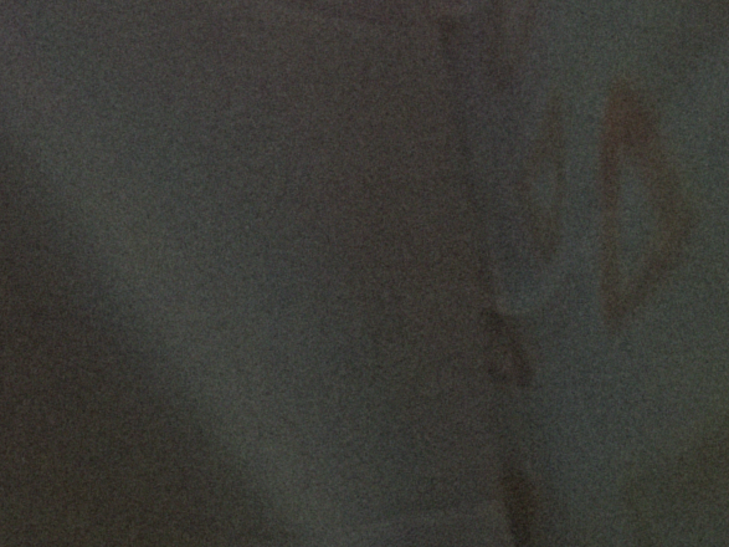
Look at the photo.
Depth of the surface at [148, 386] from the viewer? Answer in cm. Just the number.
32

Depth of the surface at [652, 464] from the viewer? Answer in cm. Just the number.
24

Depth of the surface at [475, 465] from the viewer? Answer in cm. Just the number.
35

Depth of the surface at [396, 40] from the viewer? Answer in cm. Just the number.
46

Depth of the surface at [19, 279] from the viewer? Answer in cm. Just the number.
32

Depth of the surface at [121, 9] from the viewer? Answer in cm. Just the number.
40

